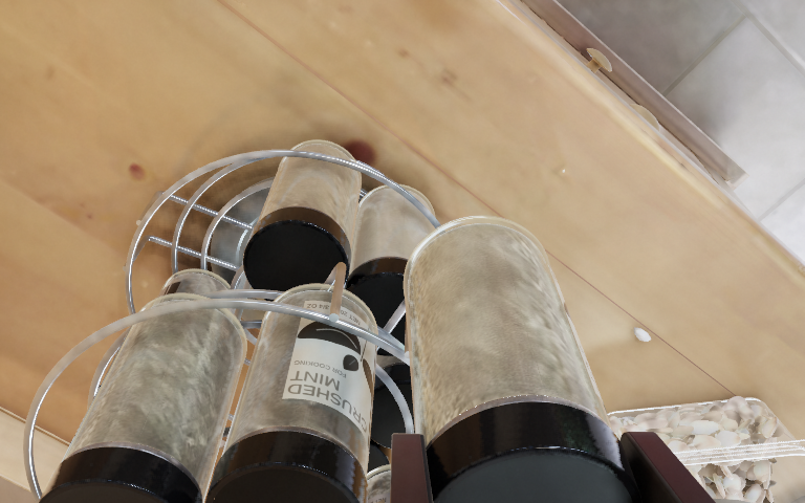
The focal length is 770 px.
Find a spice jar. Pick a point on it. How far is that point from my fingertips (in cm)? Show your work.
Where the fingertips would meet: pixel (518, 469), depth ≈ 16.7 cm
Spice jar: pixel (470, 323), depth ≈ 17.6 cm
Ahead = object depth − fingertip depth = 17.6 − 16.7 = 0.9 cm
Right of the fingertips ≈ -1.0 cm
Down from the fingertips ≈ -3.1 cm
Total distance = √(ahead² + right² + down²) = √(0.9² + (-1.0)² + (-3.1)²) = 3.4 cm
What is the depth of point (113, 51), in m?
0.384
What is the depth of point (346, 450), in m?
0.215
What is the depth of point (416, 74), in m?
0.388
